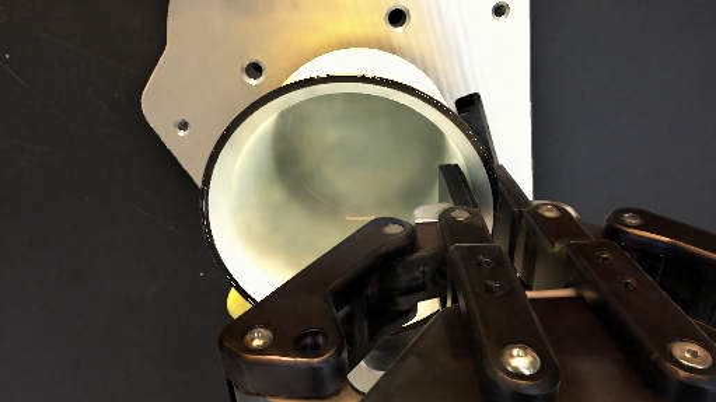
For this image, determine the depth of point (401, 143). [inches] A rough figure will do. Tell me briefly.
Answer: 9 inches or so.
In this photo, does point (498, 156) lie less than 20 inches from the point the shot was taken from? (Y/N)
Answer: Y
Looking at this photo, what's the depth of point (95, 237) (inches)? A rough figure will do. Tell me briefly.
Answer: Roughly 11 inches from the viewpoint.
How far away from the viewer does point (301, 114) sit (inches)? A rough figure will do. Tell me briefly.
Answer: Roughly 9 inches from the viewpoint.
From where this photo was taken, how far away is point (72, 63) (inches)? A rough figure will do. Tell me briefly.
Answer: Somewhere near 10 inches.
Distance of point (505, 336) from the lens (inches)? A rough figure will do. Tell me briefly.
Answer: Depth: 3 inches.
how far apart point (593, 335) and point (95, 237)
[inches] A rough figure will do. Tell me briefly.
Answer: 11 inches or so.
